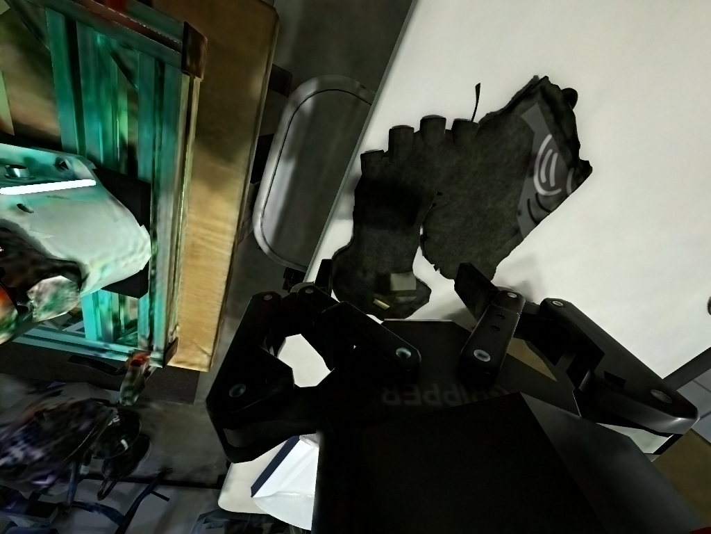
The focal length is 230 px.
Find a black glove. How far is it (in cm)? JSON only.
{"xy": [404, 169], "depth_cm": 19.6}
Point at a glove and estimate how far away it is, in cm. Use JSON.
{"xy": [514, 188], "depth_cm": 20.9}
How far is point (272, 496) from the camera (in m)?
0.469
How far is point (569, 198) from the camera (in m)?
0.229
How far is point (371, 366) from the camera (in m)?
0.079
